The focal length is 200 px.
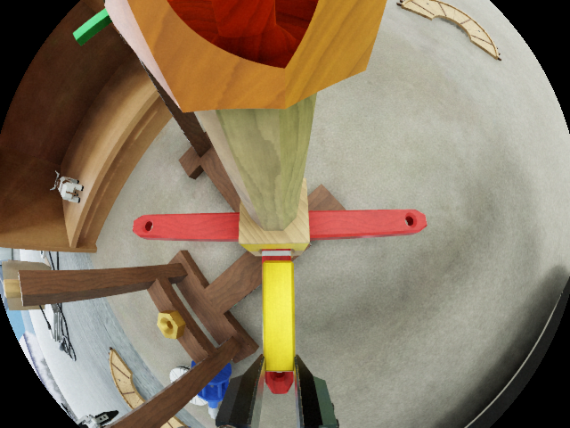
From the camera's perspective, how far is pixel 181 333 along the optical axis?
0.150 meters

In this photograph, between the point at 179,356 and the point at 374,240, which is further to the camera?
the point at 179,356

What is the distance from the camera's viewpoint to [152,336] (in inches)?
9.53

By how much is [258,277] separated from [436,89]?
1.152 ft

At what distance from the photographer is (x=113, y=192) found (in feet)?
0.926

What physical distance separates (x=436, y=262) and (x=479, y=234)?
0.076m

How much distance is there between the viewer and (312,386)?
2.46 inches

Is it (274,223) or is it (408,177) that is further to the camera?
(408,177)

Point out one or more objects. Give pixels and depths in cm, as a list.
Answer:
- yellow block (278, 288): 10.7 cm
- ox (63, 186): 19.2 cm

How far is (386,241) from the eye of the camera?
0.196 m

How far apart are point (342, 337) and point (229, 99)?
0.238m

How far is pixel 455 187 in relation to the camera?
18.3 centimetres

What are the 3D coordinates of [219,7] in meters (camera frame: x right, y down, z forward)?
(-0.008, -0.026, 0.015)

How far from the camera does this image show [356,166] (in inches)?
8.38

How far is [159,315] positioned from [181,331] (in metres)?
0.025

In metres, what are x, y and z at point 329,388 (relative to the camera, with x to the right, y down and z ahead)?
(0.054, 0.214, 0.182)

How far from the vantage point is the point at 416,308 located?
17.7 centimetres

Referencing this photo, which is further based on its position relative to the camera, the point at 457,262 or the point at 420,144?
the point at 420,144
